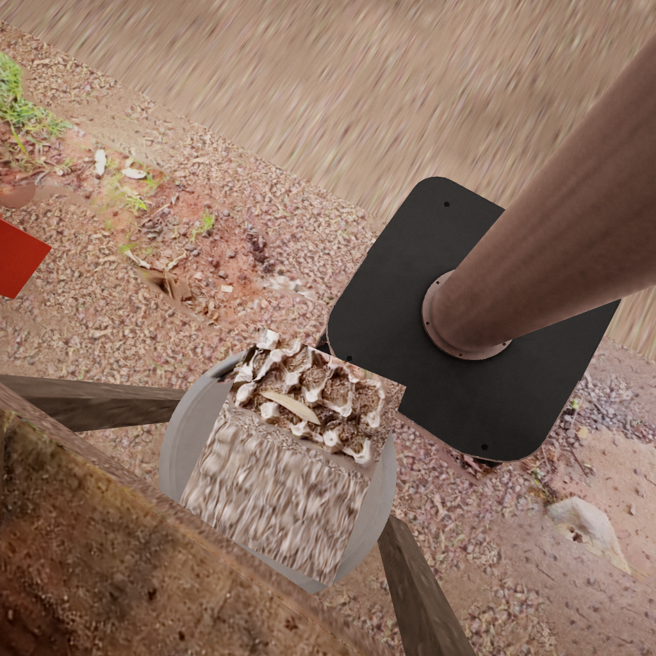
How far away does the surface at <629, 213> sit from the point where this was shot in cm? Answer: About 25.0cm.
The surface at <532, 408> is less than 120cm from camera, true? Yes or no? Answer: Yes.
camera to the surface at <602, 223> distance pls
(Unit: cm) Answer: About 27.2cm.
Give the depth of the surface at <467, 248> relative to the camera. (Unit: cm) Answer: About 77.3cm.
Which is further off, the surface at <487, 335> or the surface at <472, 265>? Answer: The surface at <487, 335>.
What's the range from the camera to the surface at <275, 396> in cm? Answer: About 50.9cm.
